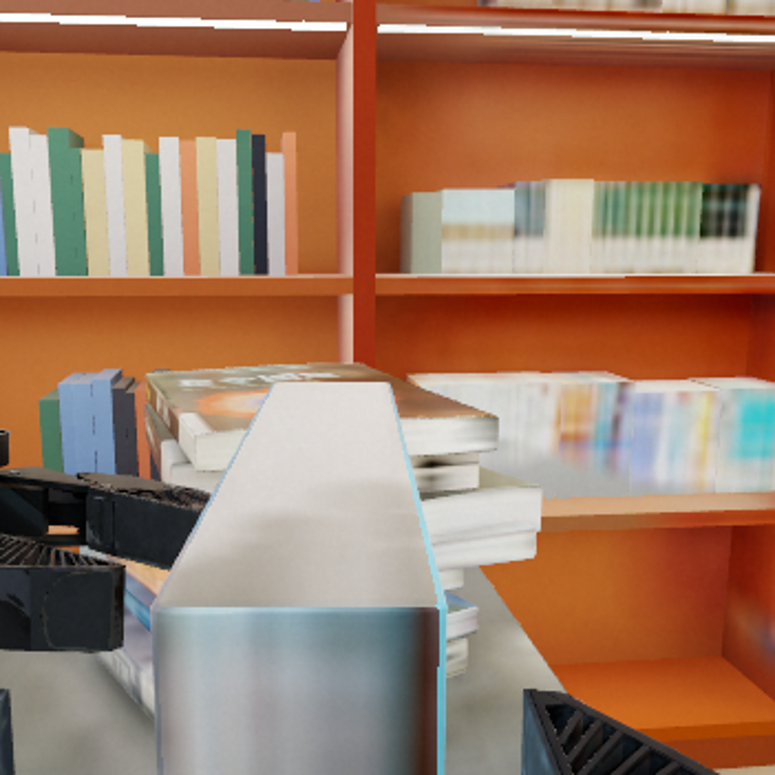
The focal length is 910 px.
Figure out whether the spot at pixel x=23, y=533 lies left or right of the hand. In this image, the spot at pixel x=23, y=533 sits on the gripper's left.
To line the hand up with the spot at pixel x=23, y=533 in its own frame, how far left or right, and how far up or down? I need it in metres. The in-plane displacement from the gripper axis to the spot at pixel x=23, y=533 amounts to 0.126m to the left and 0.043m down.
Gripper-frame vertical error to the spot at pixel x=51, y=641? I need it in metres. The TCP, moving up or down in gripper coordinates to center on the spot at pixel x=51, y=641, needs to go 0.047m down.
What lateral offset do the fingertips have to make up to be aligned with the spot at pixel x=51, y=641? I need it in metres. For the fingers to line up with the spot at pixel x=51, y=641, the hand should shift 0.084m to the left.
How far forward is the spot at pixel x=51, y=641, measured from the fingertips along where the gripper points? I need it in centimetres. The gripper's remaining advance to be level with the spot at pixel x=51, y=641 is 13.9cm.
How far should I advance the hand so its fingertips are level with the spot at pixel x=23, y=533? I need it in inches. In the pointing direction, the distance still to close between the jaws and the spot at pixel x=23, y=533 is 9.1in.
